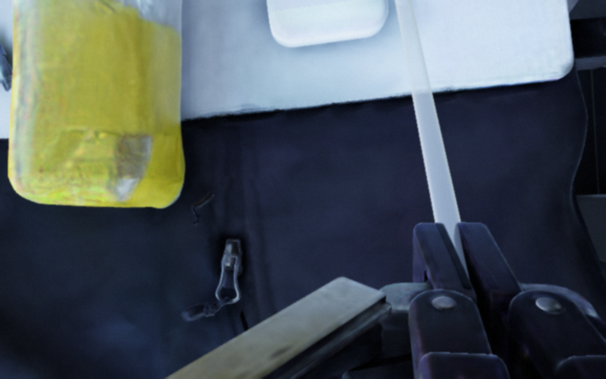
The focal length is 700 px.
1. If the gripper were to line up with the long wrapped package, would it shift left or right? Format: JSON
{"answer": "left"}
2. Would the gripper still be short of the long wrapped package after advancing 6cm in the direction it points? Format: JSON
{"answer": true}
